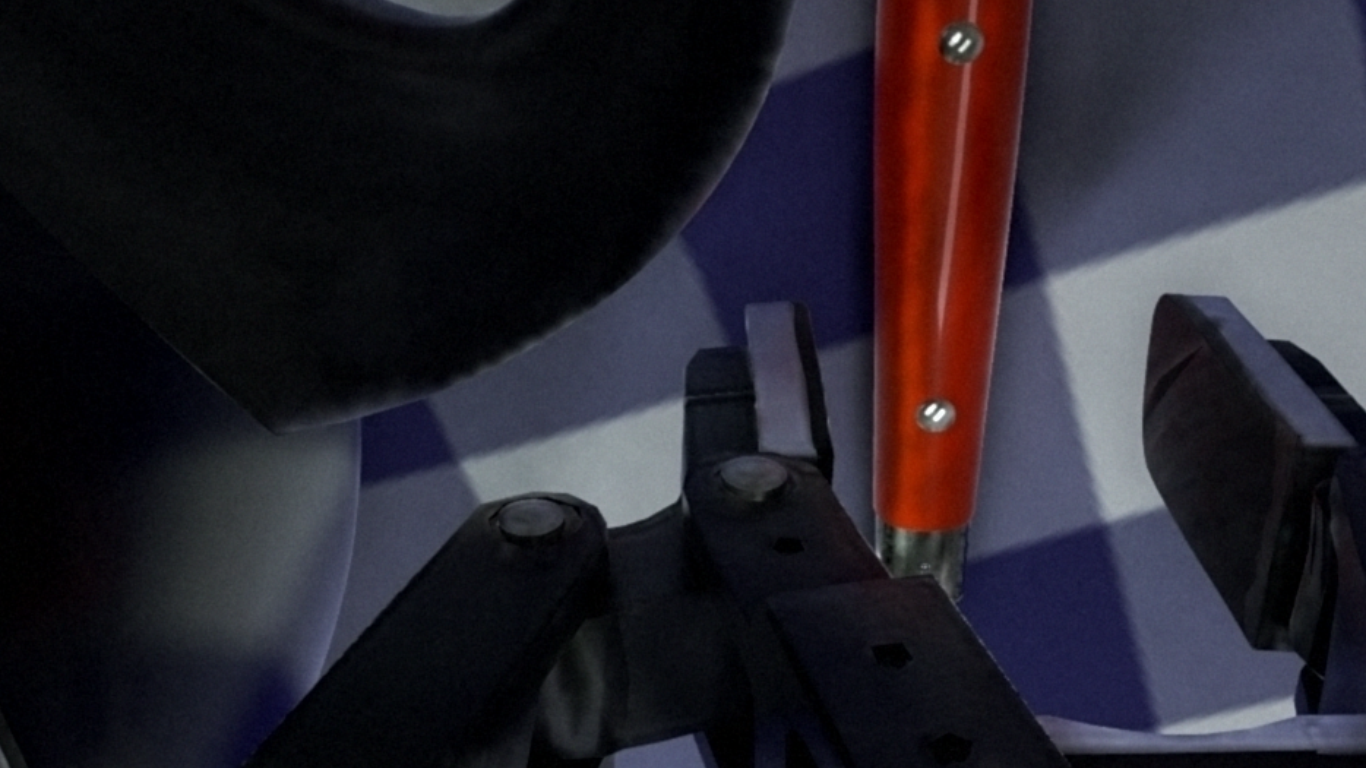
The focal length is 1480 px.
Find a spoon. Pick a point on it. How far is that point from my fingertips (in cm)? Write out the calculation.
Where the fingertips would meet: at (968, 367), depth: about 16.8 cm
Spoon: at (973, 72), depth: about 17.0 cm
Ahead = object depth - fingertip depth = 17.0 - 16.8 = 0.2 cm
Right of the fingertips: about 0.1 cm
Down from the fingertips: about -3.4 cm
Straight-line distance = sqrt(ahead^2 + right^2 + down^2) = sqrt(0.2^2 + 0.1^2 + (-3.4)^2) = 3.4 cm
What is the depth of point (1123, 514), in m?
0.212
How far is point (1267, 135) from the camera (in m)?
0.185
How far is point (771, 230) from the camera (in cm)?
19.7
